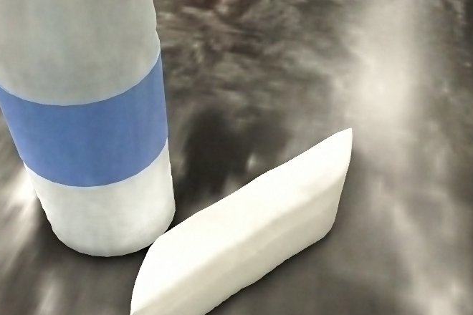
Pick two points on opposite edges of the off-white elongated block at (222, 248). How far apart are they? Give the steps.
True size ≈ 13.6 cm
Edges: (131, 309), (348, 166)
Size in the image = √((348 − 131)² + (309 − 166)²) = 260 px
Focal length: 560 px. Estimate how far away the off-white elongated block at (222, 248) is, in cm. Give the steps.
Depth = focal length × true size / size in the image = 560 × 13.6 / 260 = 29.3 cm
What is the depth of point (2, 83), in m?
0.197
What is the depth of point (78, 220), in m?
0.265
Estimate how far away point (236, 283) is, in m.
0.281
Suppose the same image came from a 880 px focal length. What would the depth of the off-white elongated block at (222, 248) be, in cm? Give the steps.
Depth = focal length × true size / size in the image = 880 × 13.6 / 260 = 46.0 cm
